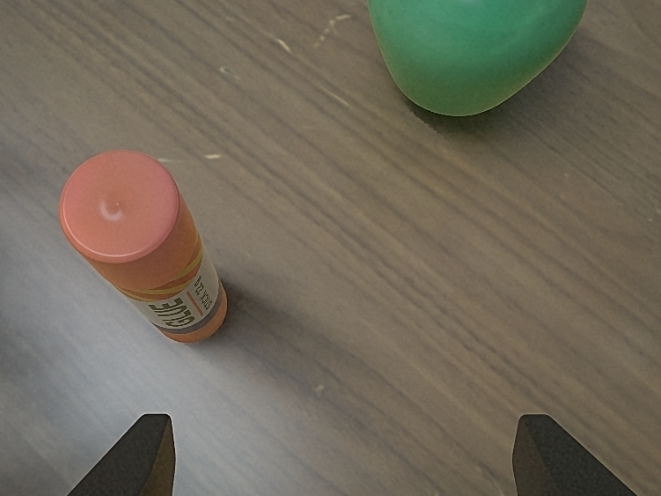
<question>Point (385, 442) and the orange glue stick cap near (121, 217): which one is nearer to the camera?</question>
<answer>The orange glue stick cap near (121, 217)</answer>
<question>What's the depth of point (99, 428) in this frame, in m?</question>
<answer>0.255m</answer>
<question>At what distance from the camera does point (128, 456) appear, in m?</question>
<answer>0.102m</answer>
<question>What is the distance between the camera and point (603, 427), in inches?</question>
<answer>10.2in</answer>
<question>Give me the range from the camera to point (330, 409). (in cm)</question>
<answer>25.8cm</answer>
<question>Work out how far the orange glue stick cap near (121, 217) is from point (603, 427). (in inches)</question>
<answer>7.0in</answer>
